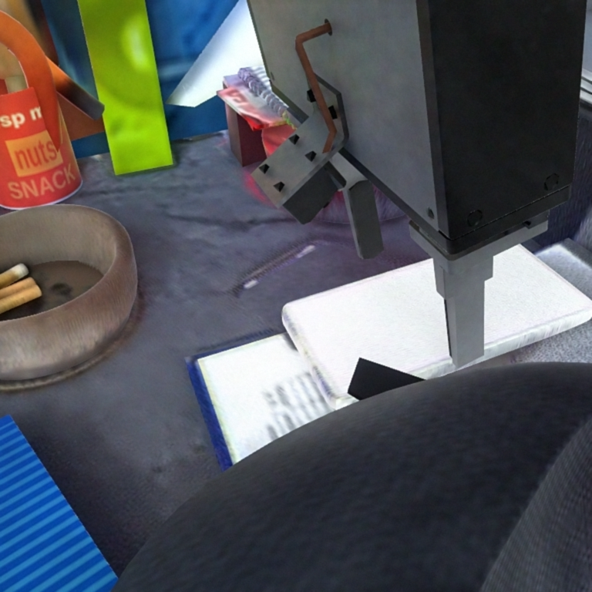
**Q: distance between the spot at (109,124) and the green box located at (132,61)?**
50 mm

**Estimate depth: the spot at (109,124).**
484 mm

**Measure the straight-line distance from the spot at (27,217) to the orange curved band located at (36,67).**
113 mm

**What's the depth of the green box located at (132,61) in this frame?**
470 mm

